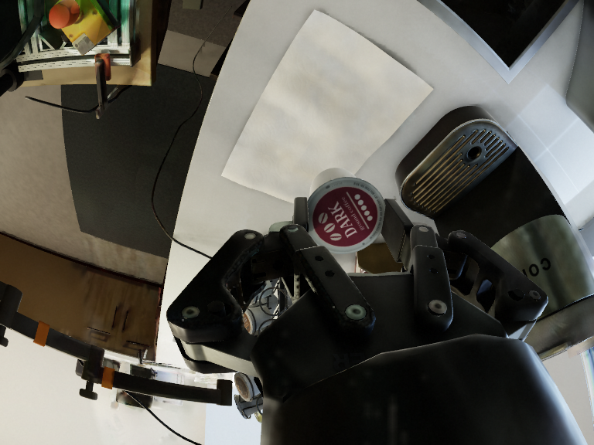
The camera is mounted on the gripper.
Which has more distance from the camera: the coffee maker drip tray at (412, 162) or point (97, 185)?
Point (97, 185).
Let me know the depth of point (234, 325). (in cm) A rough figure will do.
8 centimeters.
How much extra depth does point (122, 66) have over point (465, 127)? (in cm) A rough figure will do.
8 centimeters.
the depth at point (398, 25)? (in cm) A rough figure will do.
26 centimeters.
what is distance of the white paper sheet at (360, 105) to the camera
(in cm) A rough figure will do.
34 centimeters.
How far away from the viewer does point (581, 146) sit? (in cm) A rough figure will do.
36 centimeters.
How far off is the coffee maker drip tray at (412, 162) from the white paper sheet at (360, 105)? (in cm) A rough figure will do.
12 centimeters.
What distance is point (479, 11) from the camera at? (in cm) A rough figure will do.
34 centimeters.
